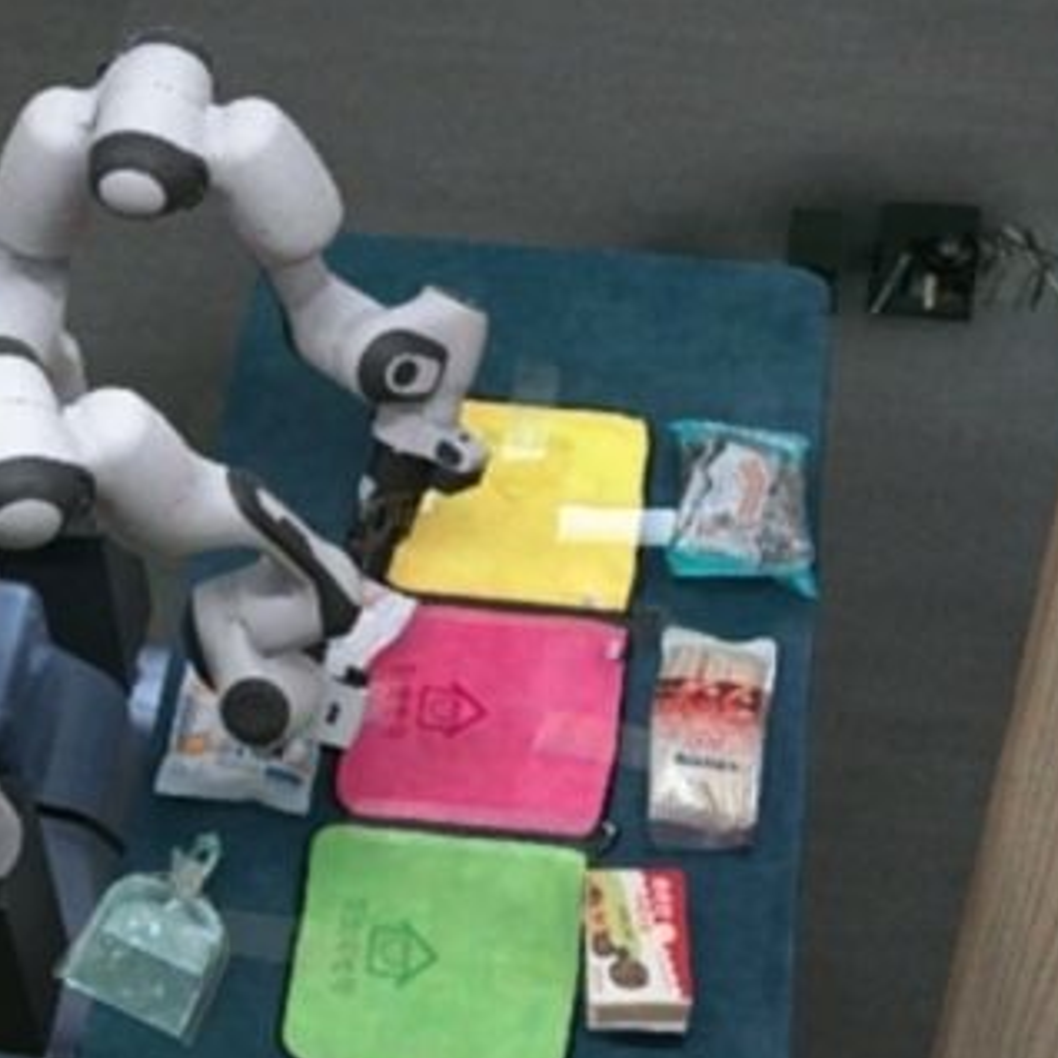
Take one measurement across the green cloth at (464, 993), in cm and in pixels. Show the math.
True size ≈ 30.2 cm
Edge pixels: (283, 975), (578, 1005)
Apparent size = √((578 − 283)² + (1005 − 975)²) = 297 px
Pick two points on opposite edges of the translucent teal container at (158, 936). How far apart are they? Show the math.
True size ≈ 21.2 cm
Edge pixels: (120, 1010), (214, 832)
Apparent size = √((214 − 120)² + (1010 − 832)²) = 201 px
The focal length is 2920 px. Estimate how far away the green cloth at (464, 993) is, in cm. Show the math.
Depth = focal length × true size / apparent size = 2920 × 30.2 / 297 = 296.9 cm
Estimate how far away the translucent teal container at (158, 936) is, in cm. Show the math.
Depth = focal length × true size / apparent size = 2920 × 21.2 / 201 = 308.0 cm
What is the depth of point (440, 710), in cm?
319.0
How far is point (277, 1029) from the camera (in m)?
2.965
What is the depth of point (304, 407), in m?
3.488
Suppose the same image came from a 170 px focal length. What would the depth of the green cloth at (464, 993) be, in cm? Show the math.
Depth = focal length × true size / apparent size = 170 × 30.2 / 297 = 17.3 cm
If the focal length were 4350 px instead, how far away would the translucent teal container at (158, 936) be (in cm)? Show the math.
Depth = focal length × true size / apparent size = 4350 × 21.2 / 201 = 458.8 cm
